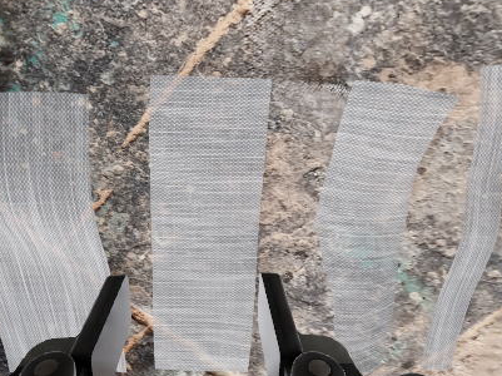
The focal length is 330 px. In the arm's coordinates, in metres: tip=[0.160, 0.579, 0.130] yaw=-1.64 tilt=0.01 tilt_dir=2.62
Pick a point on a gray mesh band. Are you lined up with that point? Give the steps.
Gray mesh band: pixel (220, 209)
Going straight down, the gripper lands at: (205, 165)
Gap right in the picture ≈ 0.014 m
Gap up in the picture ≈ -0.042 m
Picture right, in the arm's axes = (cos(yaw), sin(yaw)) = (cos(-1.64), sin(-1.64)) = (-0.069, -0.998)
Picture up, in the arm's axes = (-sin(yaw), cos(yaw)) = (0.998, -0.069)
Move = gap right × picture right + gap up × picture up = 0.014 × (-0.069, -0.998) + (-0.042) × (0.998, -0.069) = (-0.043, -0.011) m
New position = tip + move = (0.160, 0.579) + (-0.043, -0.011) = (0.117, 0.568) m
Length of the move = √((-0.043)² + (-0.011)²) = 0.044 m
Lined up (within 0.02 m)? 0.044 ≥ 0.02, so no
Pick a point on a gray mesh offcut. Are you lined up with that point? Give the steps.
Gray mesh offcut: pixel (364, 189)
Going straight down, the gripper lands at: (205, 165)
Gap right in the picture ≈ 0.139 m
Gap up in the picture ≈ -0.021 m
Picture right, in the arm's axes = (cos(yaw), sin(yaw)) = (cos(-1.64), sin(-1.64)) = (-0.069, -0.998)
Picture up, in the arm's axes = (-sin(yaw), cos(yaw)) = (0.998, -0.069)
Move = gap right × picture right + gap up × picture up = 0.139 × (-0.069, -0.998) + (-0.021) × (0.998, -0.069) = (-0.031, -0.137) m
New position = tip + move = (0.160, 0.579) + (-0.031, -0.137) = (0.129, 0.442) m
Length of the move = √((-0.031)² + (-0.137)²) = 0.140 m
Lined up (within 0.02 m)? 0.140 ≥ 0.02, so no
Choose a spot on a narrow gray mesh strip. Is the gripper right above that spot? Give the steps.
Narrow gray mesh strip: pixel (493, 110)
Going straight down, the gripper lands at: (205, 165)
Gap right in the picture ≈ 0.242 m
Gap up in the picture ≈ 0.046 m
Picture right, in the arm's axes = (cos(yaw), sin(yaw)) = (cos(-1.64), sin(-1.64)) = (-0.069, -0.998)
Picture up, in the arm's axes = (-sin(yaw), cos(yaw)) = (0.998, -0.069)
Move = gap right × picture right + gap up × picture up = 0.242 × (-0.069, -0.998) + 0.046 × (0.998, -0.069) = (0.029, -0.245) m
New position = tip + move = (0.160, 0.579) + (0.029, -0.245) = (0.189, 0.334) m
Length of the move = √(0.029² + (-0.245)²) = 0.247 m
Lined up (within 0.02 m)? 0.247 ≥ 0.02, so no
